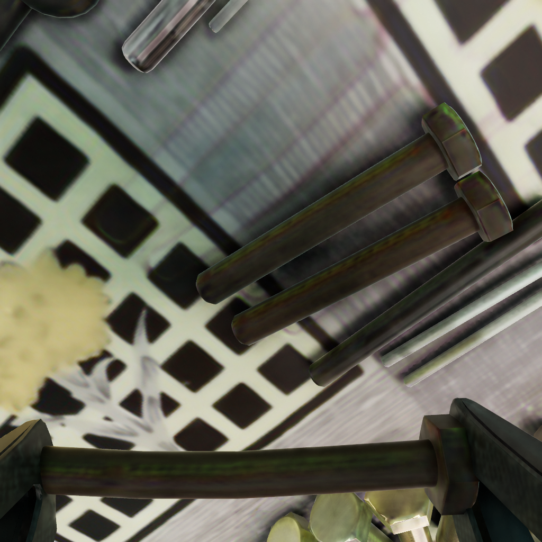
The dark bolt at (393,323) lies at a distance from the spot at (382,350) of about 1.7 cm.
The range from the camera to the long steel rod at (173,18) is 9.1 cm.
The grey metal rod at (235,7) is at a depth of 9.4 cm.
